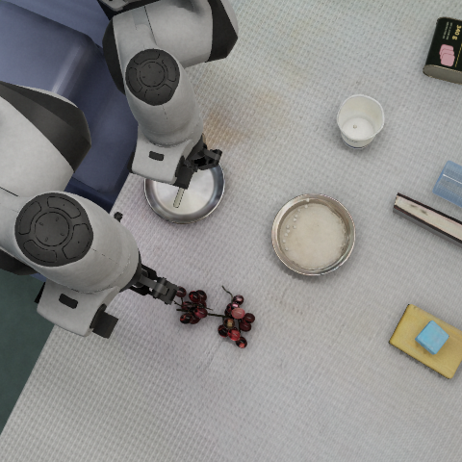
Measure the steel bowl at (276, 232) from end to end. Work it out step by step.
Real size ≈ 13.5 cm
Edge pixels: (271, 234), (356, 234)
Size in pixels = 356 − 271 = 85 px
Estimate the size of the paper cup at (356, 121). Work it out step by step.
Real size ≈ 8.6 cm
Edge pixels: (342, 139), (375, 99)
Size in pixels = √((375 − 342)² + (139 − 99)²) = 52 px
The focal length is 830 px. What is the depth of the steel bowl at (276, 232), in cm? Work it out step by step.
Distance from the camera = focal length × real size / size in pixels = 830 × 13.5 / 85 = 131.8 cm
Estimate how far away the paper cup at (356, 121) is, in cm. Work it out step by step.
Distance from the camera = focal length × real size / size in pixels = 830 × 8.6 / 52 = 137.3 cm
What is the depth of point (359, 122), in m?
1.402
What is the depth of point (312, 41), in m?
1.441
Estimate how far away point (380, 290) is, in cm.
135.5
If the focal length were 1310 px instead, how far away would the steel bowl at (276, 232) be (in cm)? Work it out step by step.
Distance from the camera = focal length × real size / size in pixels = 1310 × 13.5 / 85 = 208.1 cm
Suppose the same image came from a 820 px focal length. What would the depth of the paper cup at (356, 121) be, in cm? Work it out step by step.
Distance from the camera = focal length × real size / size in pixels = 820 × 8.6 / 52 = 135.6 cm
